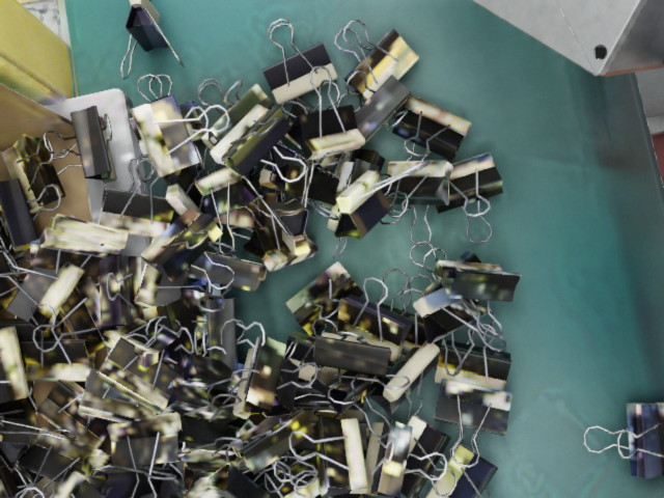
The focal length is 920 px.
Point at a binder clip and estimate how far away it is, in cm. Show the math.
Location: (354, 360)
Edge pixels: (344, 404), (356, 333)
Apparent size = sqrt((356 - 344)**2 + (404 - 333)**2) = 72 px
Physical size ~ 3.9 cm
Depth = focal length * physical size / apparent size = 920 * 3.9 / 72 = 49.8 cm
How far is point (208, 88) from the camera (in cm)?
59.0
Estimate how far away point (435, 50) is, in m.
0.578
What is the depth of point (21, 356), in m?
0.531
